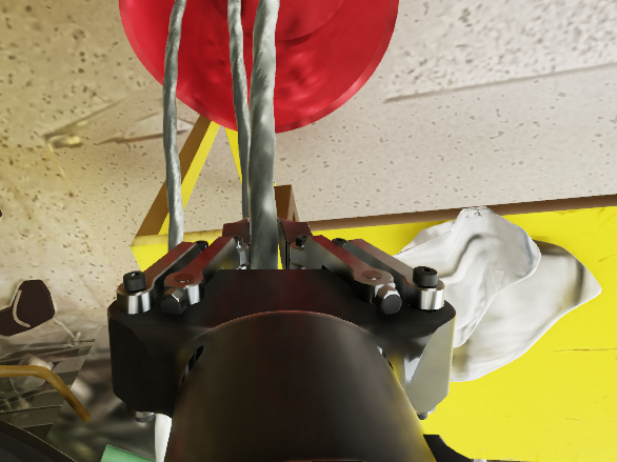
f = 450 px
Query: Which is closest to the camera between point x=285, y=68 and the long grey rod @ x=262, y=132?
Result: The long grey rod @ x=262, y=132.
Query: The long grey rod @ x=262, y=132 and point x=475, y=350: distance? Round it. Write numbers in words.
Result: Twenty-nine centimetres.
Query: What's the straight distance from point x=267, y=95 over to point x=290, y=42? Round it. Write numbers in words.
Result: Sixty centimetres.
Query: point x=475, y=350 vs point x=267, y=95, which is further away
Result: Point x=475, y=350.
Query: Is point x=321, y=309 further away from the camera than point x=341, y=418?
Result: Yes.
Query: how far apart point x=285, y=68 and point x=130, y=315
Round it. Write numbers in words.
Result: Sixty-six centimetres.
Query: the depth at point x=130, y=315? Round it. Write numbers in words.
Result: Eleven centimetres.
